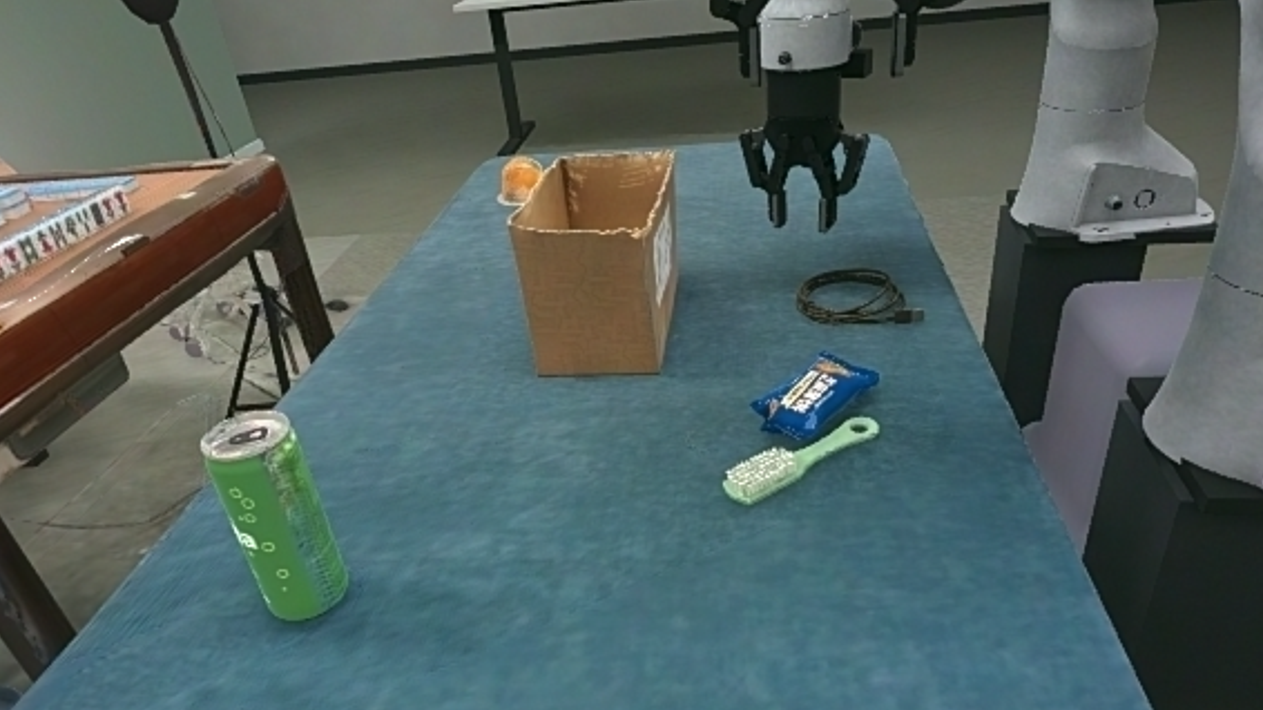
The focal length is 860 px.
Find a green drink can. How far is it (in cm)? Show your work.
Pixel: (286, 548)
Opposite edges: (237, 415), (313, 618)
Apparent size = √((313 − 237)² + (618 − 415)²) = 217 px
Real size ≈ 15.0 cm
Depth = focal length × real size / apparent size = 860 × 15.0 / 217 = 59.4 cm
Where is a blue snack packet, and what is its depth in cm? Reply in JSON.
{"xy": [817, 387], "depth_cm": 74.8}
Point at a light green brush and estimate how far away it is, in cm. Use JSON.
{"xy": [741, 487], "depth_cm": 67.3}
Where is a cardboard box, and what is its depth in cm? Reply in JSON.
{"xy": [619, 280], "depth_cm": 80.7}
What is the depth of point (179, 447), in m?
2.314
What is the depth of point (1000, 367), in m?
1.171
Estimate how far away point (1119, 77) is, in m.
0.954
